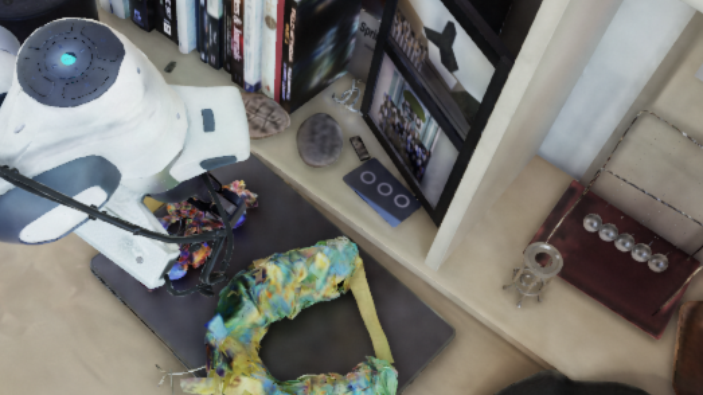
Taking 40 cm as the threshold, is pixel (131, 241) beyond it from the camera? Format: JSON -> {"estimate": true}
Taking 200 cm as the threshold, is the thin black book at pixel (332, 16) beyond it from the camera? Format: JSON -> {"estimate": false}
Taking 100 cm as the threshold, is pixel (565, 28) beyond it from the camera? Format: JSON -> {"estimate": false}
